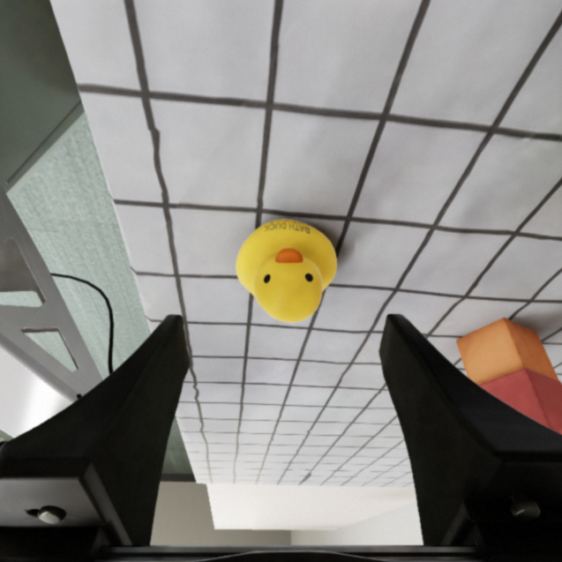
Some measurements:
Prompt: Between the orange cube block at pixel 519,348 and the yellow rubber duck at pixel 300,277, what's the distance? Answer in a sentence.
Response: distance from the orange cube block at pixel 519,348 to the yellow rubber duck at pixel 300,277 is roughly 6.1 in

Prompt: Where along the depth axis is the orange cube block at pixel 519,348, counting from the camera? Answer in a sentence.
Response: The z-distance from the camera to the orange cube block at pixel 519,348 is 8.6 in.

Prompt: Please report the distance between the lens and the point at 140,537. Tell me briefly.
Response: The point at 140,537 sits 4.0 in from the camera.

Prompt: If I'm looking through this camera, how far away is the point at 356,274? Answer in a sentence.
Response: The distance between the camera and the point at 356,274 comes out to 7.8 in.

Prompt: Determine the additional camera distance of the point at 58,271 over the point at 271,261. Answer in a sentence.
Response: The point at 58,271 is more remote from the camera than the point at 271,261 by 50.2 in.

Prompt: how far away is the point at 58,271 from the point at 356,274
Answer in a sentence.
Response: A straight line from the point at 356,274 to the point at 58,271 would be 59.4 in long.

